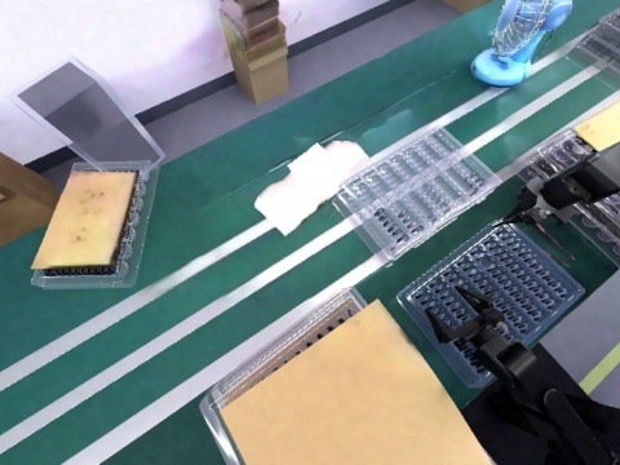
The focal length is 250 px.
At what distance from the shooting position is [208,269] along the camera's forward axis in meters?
0.746

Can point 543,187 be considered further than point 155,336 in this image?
No

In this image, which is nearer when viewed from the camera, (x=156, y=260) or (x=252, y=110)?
(x=156, y=260)

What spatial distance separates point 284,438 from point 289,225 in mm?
570

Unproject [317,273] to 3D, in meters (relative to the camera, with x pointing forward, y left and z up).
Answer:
(0.753, -0.014, -0.121)

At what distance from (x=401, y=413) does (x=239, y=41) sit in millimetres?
1975

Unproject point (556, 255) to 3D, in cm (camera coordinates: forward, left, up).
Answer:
(79.6, -73.6, -6.7)

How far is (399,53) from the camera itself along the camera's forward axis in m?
1.103

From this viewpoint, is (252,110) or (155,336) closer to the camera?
(155,336)

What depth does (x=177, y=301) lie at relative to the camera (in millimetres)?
710

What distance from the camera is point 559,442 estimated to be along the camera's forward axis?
0.489 meters

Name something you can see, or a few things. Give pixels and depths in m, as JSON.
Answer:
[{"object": "clear tray", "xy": [337, 202], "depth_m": 0.812}, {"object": "white cloth sheet", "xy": [322, 171], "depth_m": 0.881}]

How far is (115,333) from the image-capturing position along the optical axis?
67.4cm

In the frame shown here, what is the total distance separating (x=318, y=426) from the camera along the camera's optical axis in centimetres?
31.1

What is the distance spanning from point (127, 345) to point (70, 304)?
0.735 ft

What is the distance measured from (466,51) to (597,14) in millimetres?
685

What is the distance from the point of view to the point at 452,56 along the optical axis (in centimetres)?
110.2

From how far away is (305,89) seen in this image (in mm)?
2038
